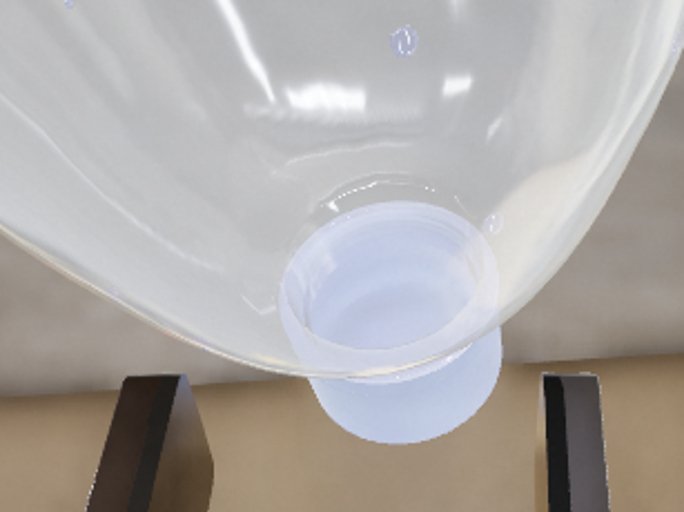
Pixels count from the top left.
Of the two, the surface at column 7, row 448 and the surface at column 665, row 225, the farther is the surface at column 7, row 448.
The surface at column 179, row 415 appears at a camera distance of 12.7cm.
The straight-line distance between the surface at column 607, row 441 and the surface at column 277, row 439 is 7.2cm.
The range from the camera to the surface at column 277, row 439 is 23.0cm.
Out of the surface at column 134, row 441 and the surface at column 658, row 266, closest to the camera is the surface at column 134, row 441.
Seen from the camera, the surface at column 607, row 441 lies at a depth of 21.3cm.
